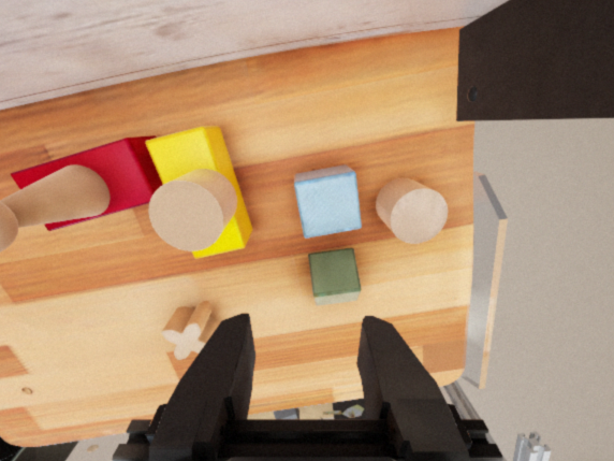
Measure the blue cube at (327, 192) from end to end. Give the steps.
True size ≈ 3.5 cm
Opposite edges: (323, 168), (334, 232)
Size in the image = sqrt((334 - 323)^2 + (232 - 168)^2) = 65 px
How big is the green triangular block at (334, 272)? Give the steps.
True size ≈ 3.6 cm
Opposite edges: (331, 250), (338, 302)
Size in the image = sqrt((338 - 331)^2 + (302 - 250)^2) = 52 px
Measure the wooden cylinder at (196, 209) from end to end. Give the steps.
True size ≈ 3.8 cm
Opposite edges: (155, 231), (234, 191)
Size in the image = sqrt((234 - 155)^2 + (231 - 191)^2) = 89 px
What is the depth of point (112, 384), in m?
0.226
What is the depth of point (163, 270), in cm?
18.7
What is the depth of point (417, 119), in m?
0.154
